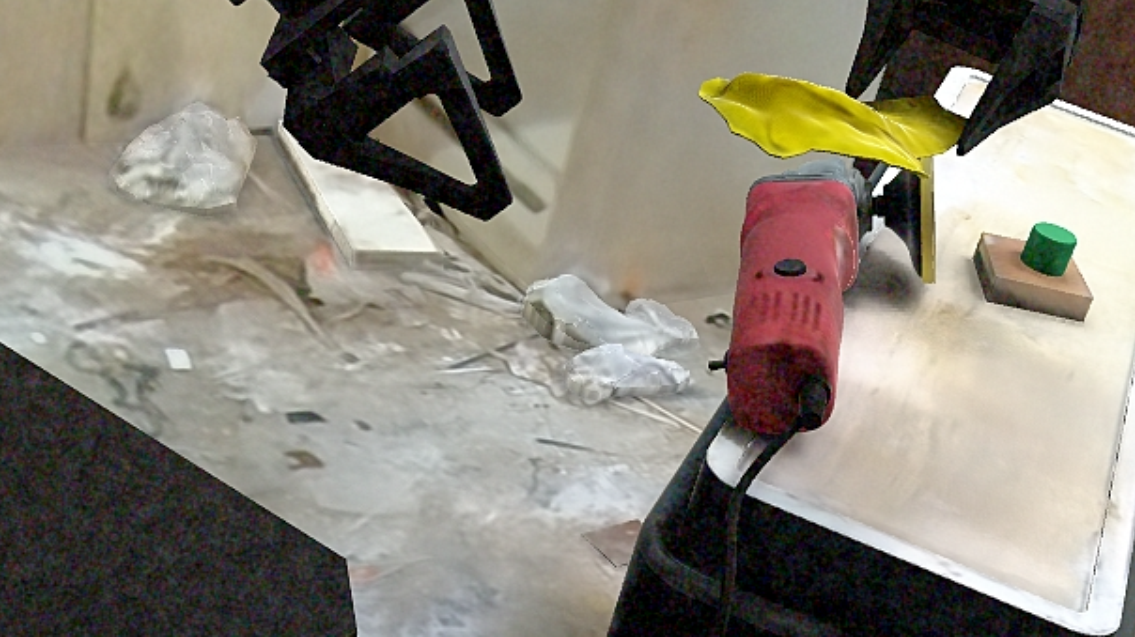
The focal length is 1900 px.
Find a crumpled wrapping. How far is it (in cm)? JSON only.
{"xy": [630, 374], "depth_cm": 231.1}
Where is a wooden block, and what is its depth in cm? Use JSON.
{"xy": [1049, 295], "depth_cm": 118.7}
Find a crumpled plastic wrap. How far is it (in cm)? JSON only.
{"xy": [156, 170], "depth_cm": 246.6}
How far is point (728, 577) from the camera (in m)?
0.870
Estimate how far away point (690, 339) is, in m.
2.472
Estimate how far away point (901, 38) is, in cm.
100.5
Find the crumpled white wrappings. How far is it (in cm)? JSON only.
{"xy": [577, 309], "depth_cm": 239.1}
